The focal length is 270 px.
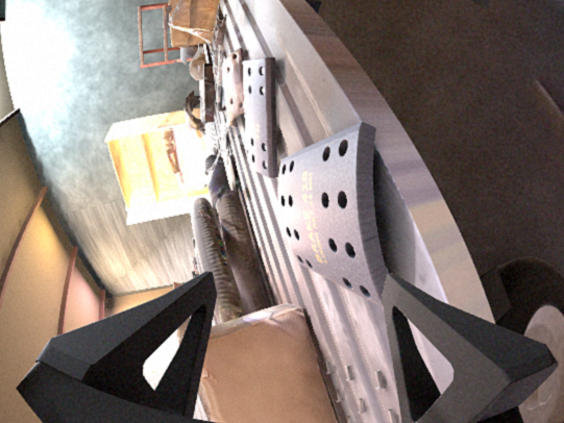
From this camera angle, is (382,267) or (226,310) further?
(226,310)

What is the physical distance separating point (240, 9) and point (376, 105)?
1.613ft

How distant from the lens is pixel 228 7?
629mm

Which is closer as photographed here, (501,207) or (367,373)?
(367,373)

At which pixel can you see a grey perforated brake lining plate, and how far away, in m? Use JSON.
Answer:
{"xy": [334, 176], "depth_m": 0.225}

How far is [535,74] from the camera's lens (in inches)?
15.87

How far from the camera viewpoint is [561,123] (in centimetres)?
37.6

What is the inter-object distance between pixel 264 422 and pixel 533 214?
2.635 ft

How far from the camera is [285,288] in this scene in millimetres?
579

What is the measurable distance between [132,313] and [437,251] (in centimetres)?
18.8

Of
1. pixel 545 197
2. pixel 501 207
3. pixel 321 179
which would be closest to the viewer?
pixel 321 179

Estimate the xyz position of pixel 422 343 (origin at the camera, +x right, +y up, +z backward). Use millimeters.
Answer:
(114, -110, -185)

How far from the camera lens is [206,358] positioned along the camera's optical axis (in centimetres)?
41.9

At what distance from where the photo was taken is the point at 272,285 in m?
0.680

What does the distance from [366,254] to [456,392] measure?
0.495ft

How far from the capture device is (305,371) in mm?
440

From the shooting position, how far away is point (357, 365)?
0.308 m

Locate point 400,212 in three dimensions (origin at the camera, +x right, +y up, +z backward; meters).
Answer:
(0.089, -0.001, -0.192)
